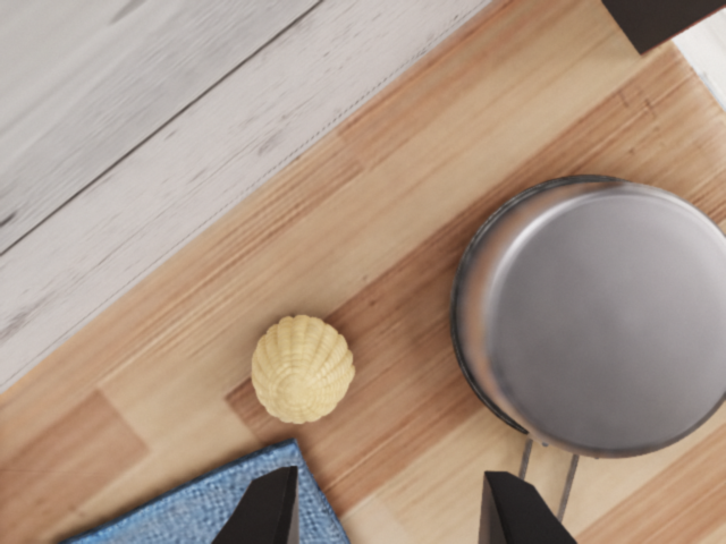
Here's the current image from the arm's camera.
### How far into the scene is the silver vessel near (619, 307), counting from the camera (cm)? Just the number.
19.0

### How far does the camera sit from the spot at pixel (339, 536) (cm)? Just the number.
21.2

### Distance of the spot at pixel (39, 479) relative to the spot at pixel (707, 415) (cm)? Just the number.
22.7

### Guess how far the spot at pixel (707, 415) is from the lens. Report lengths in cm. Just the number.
19.4

